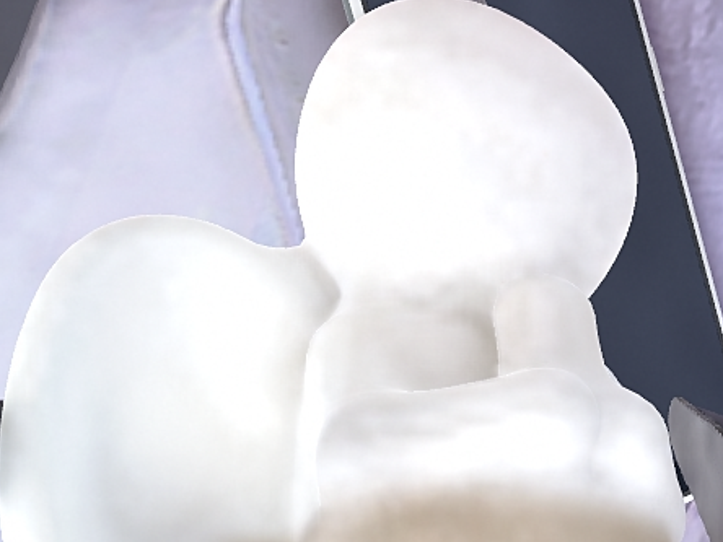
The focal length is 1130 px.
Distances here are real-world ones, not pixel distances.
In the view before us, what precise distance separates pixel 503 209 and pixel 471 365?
19 millimetres

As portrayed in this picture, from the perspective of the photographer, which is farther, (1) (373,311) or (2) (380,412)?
(1) (373,311)

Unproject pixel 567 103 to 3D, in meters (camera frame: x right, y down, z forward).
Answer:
(0.025, -0.020, 0.137)

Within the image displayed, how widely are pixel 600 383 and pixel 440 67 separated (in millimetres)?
42

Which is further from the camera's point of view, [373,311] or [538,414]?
[373,311]

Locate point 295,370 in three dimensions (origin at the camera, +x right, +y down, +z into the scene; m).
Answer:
(-0.008, 0.013, 0.145)

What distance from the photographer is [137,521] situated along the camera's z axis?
135 millimetres

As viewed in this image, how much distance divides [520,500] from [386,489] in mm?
13

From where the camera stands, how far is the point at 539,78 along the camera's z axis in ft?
0.450

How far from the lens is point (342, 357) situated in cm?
13.0

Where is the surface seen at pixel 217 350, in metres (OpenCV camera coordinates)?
(-0.018, 0.010, 0.145)

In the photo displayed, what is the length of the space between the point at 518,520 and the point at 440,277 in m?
0.034

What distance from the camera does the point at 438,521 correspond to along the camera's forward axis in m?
0.111

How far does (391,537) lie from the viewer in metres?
0.111

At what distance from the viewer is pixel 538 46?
5.66 inches

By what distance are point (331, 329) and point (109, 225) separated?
0.031 metres

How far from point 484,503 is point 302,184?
0.177ft

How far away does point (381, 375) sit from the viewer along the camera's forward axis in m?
0.126

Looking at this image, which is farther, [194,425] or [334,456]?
[194,425]

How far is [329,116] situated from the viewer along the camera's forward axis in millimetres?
142

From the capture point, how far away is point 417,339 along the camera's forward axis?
13.3cm
